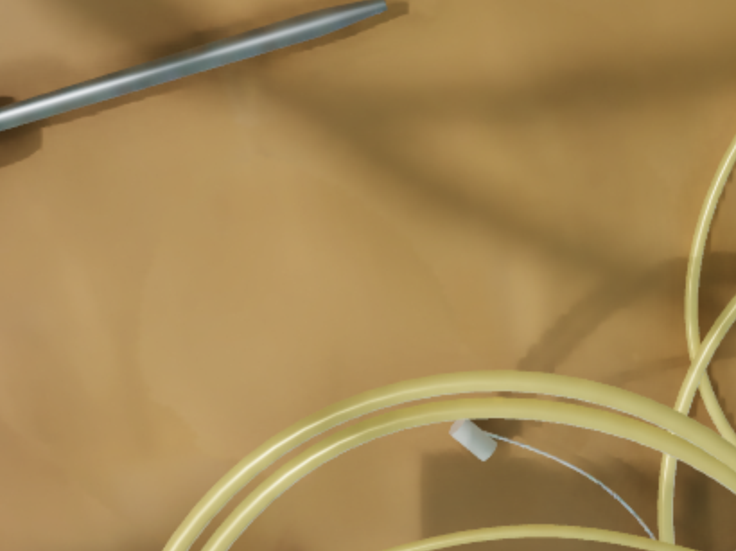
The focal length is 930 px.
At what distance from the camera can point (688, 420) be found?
6.4 cm

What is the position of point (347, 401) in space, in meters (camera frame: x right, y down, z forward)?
(-0.001, 0.009, 0.066)

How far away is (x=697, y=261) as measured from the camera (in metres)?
0.11

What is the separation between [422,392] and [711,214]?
61 millimetres

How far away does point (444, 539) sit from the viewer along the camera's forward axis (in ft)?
0.23

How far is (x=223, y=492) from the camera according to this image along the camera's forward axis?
68 millimetres

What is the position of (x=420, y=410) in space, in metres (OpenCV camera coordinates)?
(0.004, 0.009, 0.065)

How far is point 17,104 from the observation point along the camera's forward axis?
108 millimetres

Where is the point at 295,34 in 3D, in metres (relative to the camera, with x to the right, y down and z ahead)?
(-0.008, -0.027, 0.104)

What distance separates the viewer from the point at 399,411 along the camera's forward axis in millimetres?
66

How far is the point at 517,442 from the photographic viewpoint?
120 millimetres

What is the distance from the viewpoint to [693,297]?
4.44 inches

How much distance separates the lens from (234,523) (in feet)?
0.22
